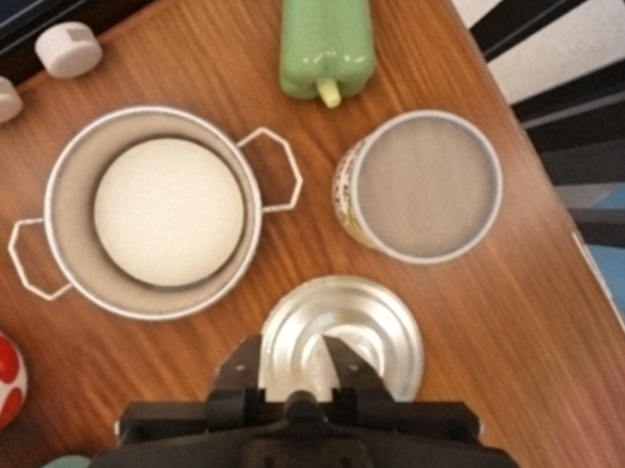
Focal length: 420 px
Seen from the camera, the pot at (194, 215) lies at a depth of 0.22m.
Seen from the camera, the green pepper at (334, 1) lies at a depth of 0.19m.
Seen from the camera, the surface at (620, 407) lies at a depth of 0.26m.
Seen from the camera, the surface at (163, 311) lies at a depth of 0.19m.
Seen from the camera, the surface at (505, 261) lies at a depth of 0.24m.
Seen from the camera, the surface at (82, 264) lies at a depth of 0.20m.
